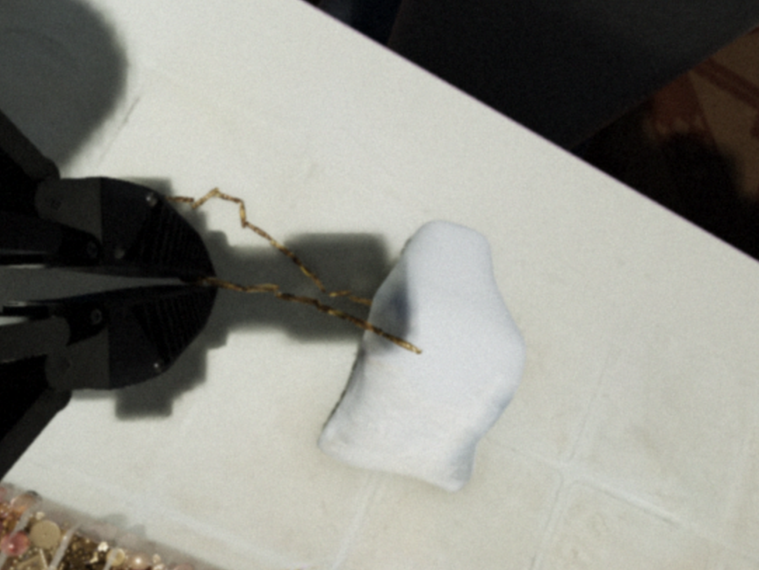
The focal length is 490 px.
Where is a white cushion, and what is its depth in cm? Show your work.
Location: (397, 426)
Edge pixels: (394, 472), (486, 240)
Span in pixels = √((486 - 394)² + (472 - 240)²) = 250 px
Real span ≈ 10.6 cm
Depth = focal length × real span / span in pixels = 490 × 10.6 / 250 = 20.8 cm
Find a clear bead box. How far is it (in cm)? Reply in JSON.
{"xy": [176, 563], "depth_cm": 21.0}
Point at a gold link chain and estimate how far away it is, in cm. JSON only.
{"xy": [344, 316], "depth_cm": 17.9}
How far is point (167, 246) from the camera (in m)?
0.151
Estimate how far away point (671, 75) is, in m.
0.286
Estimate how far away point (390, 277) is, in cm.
20.2
